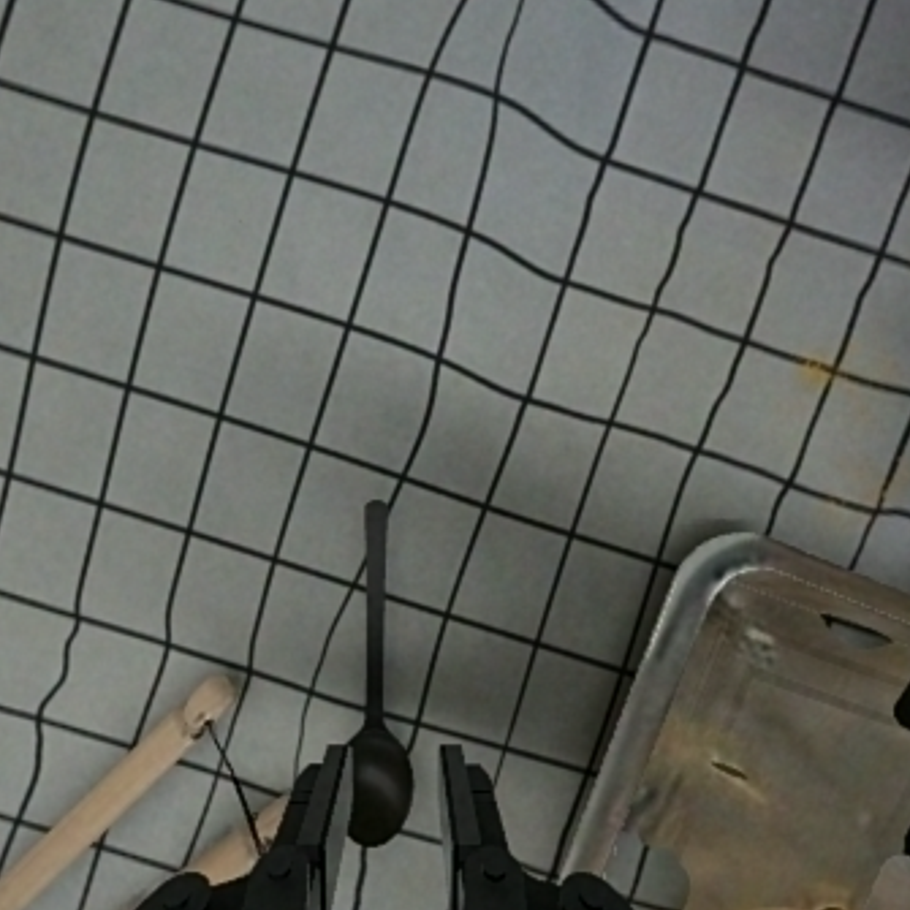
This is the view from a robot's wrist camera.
how far in front of the tool tip is the black spoon at 389,810, along the approach Answer: 4.8cm
how far to the spot at pixel 153,740 from the fingertips Answer: 10.6cm
The black spoon at 389,810 is the target. How far do I shift sideways and vertically to align? Answer: Left: 0.4cm / down: 4.9cm
Determine how far the end effector tips are from the spot at pixel 531,335. Answer: 16.4cm
